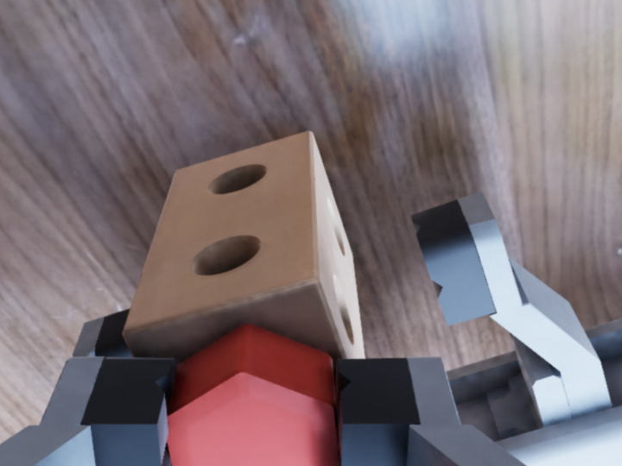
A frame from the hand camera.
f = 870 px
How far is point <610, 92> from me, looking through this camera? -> 33.3 centimetres
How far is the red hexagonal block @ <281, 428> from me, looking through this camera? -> 11.4 centimetres
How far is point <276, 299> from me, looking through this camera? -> 12.0 centimetres
